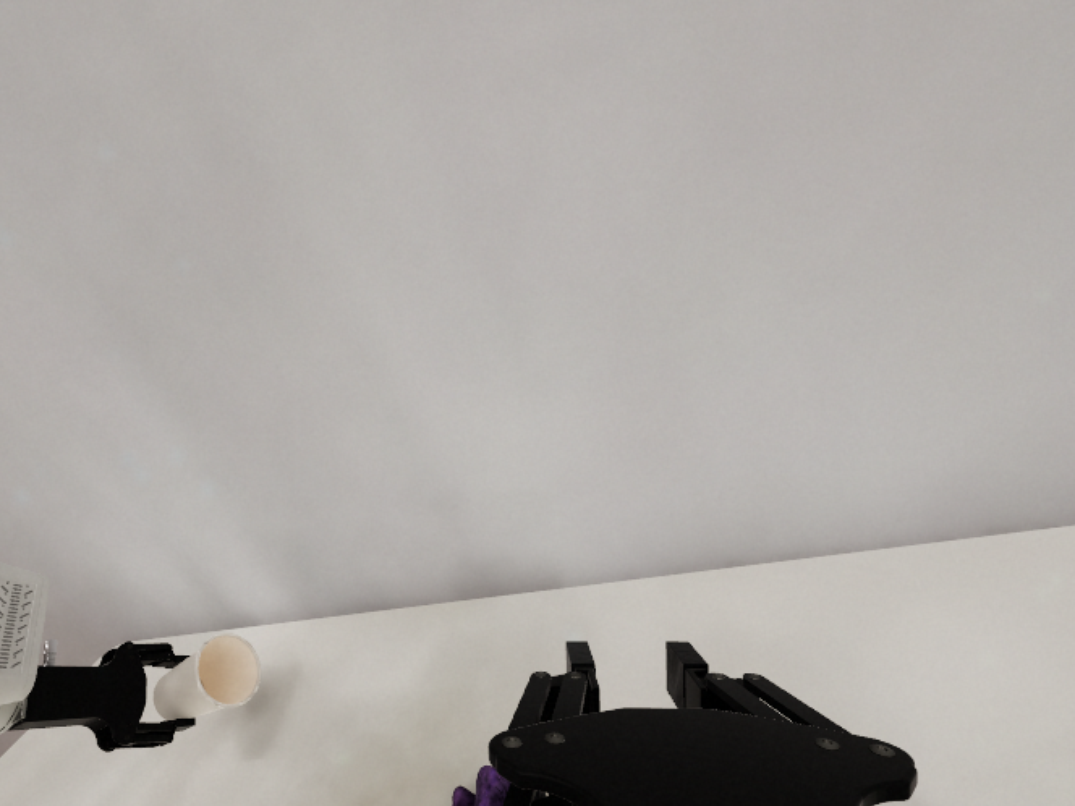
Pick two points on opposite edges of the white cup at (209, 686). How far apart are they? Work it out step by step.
Physical span ~ 6.1 cm
Endpoints: (187, 658), (227, 707)
Span in pixels = sqrt((227 - 187)**2 + (707 - 658)**2) = 63 px
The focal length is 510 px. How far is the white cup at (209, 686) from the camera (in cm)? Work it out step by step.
Distance from the camera = focal length * physical span / span in pixels = 510 * 6.1 / 63 = 49.4 cm
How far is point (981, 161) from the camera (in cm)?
26.8
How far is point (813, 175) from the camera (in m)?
0.288
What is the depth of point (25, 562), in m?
0.788
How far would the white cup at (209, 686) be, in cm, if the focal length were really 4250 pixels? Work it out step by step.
Distance from the camera = focal length * physical span / span in pixels = 4250 * 6.1 / 63 = 411.5 cm
